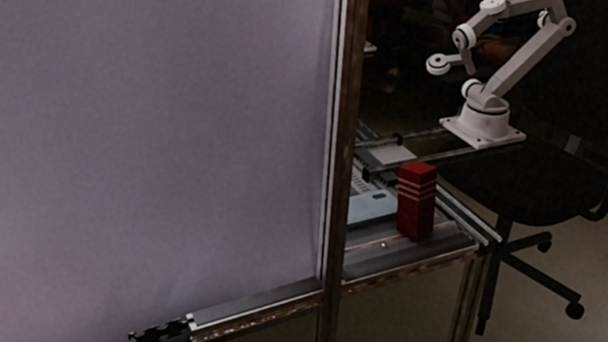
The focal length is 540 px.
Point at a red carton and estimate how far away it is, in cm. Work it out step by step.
Location: (425, 177)
Opposite edges: (415, 238), (417, 161)
Size in pixels = √((417 - 415)² + (238 - 161)²) = 77 px
True size ≈ 13.2 cm
Depth = focal length · true size / size in pixels = 540 · 13.2 / 77 = 92.6 cm
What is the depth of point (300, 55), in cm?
65.0
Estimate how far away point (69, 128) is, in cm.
56.4
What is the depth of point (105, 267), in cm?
66.5
